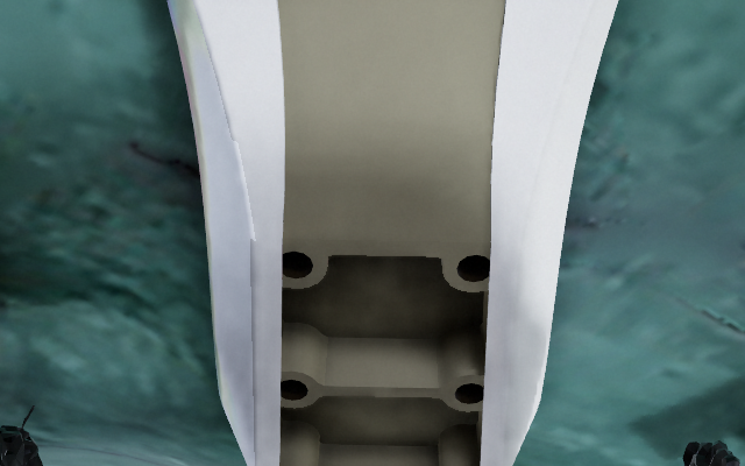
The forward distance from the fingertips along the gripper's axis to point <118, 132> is 17mm.
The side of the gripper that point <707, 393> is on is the right.
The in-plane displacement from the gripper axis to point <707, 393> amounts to 57mm right and 14mm down.
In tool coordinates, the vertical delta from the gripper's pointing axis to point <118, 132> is 38mm up.
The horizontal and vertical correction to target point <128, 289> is 34mm left and 10mm up.
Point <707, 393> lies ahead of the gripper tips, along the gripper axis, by 36mm.
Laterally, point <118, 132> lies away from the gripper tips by 28mm left.
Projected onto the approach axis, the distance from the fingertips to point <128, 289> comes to 28mm.
